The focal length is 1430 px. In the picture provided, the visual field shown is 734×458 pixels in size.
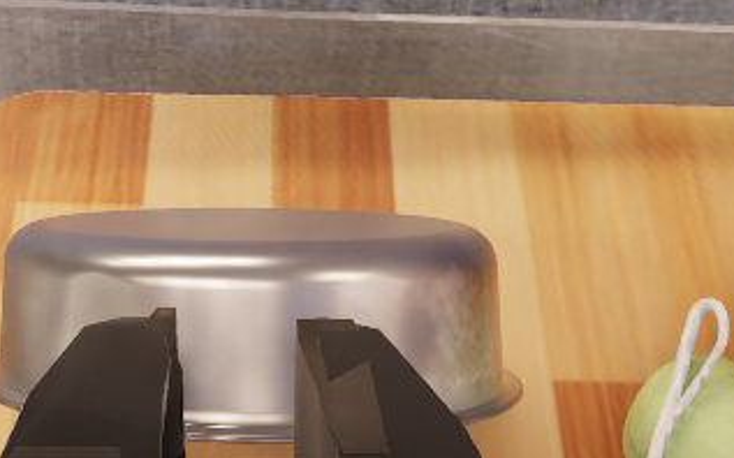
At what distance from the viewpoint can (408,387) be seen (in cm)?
14.5

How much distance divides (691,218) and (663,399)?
8.6 cm

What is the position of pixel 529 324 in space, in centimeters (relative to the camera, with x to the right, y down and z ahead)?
(3.5, 2.1, 31.7)

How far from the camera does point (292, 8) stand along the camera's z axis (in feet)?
1.26

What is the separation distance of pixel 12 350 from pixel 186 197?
0.10 metres

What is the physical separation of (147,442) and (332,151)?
0.731 feet

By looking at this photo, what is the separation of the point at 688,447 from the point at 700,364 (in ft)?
0.06

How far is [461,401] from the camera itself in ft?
0.76

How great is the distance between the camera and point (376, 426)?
0.443ft

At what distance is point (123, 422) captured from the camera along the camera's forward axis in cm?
13.5

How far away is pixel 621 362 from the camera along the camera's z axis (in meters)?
0.31

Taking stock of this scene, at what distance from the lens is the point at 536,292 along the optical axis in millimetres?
323

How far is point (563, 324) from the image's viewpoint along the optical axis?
1.041 ft

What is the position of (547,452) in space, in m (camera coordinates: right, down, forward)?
(0.036, 0.045, 0.293)

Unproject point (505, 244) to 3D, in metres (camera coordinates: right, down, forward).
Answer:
(0.032, 0.003, 0.333)

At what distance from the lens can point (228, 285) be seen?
0.703ft
